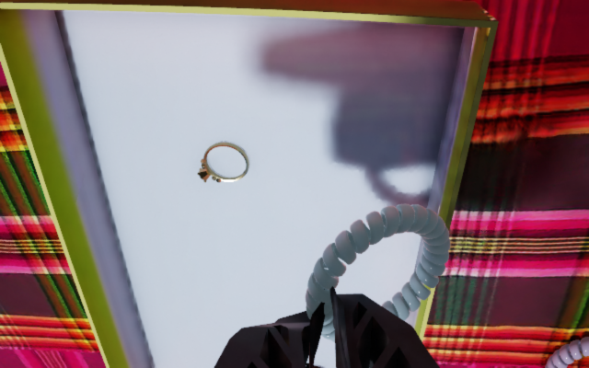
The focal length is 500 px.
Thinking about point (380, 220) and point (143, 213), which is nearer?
point (380, 220)

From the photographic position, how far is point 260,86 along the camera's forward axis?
192 mm

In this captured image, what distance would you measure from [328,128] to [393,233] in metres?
0.067

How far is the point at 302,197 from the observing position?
0.728ft

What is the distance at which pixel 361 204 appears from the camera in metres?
0.221

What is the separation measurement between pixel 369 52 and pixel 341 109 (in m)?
0.025

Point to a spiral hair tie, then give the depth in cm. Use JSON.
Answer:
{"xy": [416, 219], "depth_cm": 15.0}

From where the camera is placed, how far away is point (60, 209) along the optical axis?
203mm

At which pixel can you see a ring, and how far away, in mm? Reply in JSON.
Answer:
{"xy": [204, 175], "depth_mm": 215}

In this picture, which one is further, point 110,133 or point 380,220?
point 110,133

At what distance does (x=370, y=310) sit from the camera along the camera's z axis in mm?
143

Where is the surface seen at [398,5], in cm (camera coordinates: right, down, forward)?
(3.3, -5.6, 15.7)

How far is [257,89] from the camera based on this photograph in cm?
19.3

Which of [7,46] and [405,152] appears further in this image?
[405,152]

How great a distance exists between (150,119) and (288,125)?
0.188 ft

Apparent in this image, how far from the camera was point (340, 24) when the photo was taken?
0.574ft

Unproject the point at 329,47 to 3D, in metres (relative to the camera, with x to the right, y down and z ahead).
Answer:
(0.013, -0.049, 0.180)

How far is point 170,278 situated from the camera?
10.37 inches

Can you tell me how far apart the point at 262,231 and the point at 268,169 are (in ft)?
0.118
